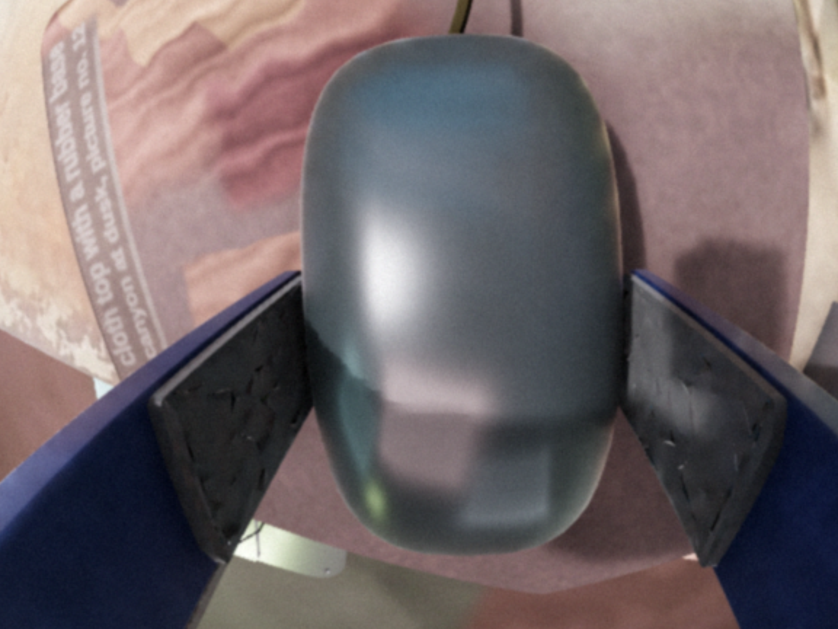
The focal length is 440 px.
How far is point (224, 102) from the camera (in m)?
0.09
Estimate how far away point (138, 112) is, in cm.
8.6
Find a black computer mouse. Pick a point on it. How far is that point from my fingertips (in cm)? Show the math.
Where the fingertips would meet: at (466, 331), depth ≈ 8.7 cm
Black computer mouse: at (418, 146), depth ≈ 5.5 cm
Forward = object depth - fingertip depth = 5.5 - 8.7 = -3.2 cm
Right of the fingertips ≈ -0.9 cm
Down from the fingertips ≈ -2.4 cm
Straight-line distance = √(forward² + right² + down²) = √((-3.2)² + (-0.9)² + (-2.4)²) = 4.1 cm
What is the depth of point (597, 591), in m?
1.29
